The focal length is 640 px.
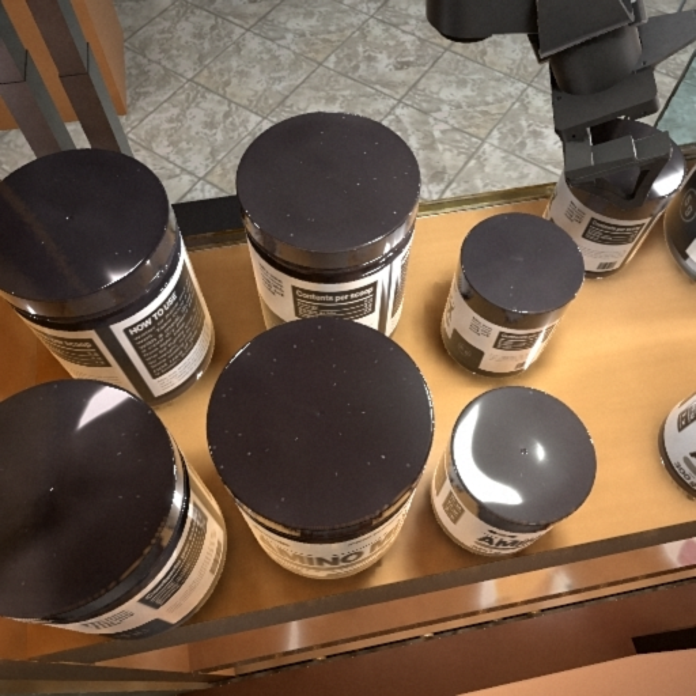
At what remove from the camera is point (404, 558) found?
48.2 centimetres

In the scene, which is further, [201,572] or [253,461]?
[201,572]

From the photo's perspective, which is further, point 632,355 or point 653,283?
point 653,283

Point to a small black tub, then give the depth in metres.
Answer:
[502,541], 0.430 metres

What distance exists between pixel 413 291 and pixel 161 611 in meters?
0.345

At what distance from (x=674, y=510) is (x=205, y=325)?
1.317 ft

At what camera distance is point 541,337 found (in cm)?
49.4

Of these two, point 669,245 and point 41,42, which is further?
point 41,42

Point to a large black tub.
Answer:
(137,333)

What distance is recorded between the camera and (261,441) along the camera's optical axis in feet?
1.103

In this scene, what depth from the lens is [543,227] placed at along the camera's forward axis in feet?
1.598

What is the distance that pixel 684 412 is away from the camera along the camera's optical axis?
0.484 metres

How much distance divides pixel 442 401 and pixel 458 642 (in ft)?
3.239

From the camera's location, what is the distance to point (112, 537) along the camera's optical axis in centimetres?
31.2

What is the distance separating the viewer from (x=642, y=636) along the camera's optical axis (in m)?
1.291

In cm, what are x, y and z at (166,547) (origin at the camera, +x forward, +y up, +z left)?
(33.2, -10.4, 9.5)

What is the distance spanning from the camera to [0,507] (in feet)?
1.045

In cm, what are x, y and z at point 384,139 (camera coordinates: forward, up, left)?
(43.9, 14.4, -2.5)

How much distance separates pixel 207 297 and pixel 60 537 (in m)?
0.312
